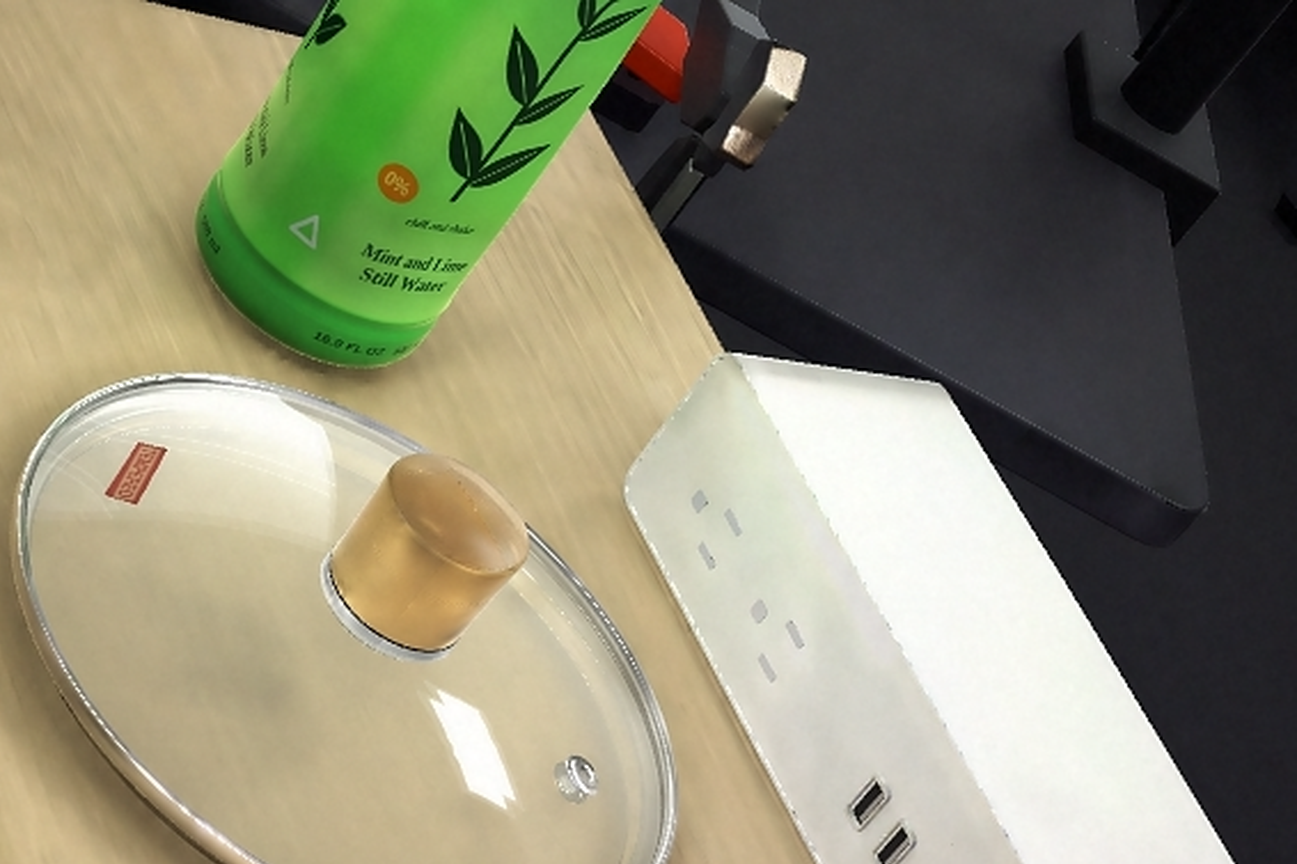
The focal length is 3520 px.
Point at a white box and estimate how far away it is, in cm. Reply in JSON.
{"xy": [913, 812], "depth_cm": 82.0}
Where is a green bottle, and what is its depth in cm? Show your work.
Position in the image: (427, 120)
Opposite edges: (296, 50), (518, 206)
Size in the image = √((518 - 296)² + (206 - 50)²) = 271 px
Actual size ≈ 6.6 cm
Depth = focal length · actual size / size in the image = 3520 · 6.6 / 271 = 85.7 cm
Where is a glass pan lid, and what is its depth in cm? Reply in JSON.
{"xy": [477, 800], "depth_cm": 75.8}
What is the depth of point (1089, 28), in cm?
139.0
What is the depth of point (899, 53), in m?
1.27
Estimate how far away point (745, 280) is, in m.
1.10
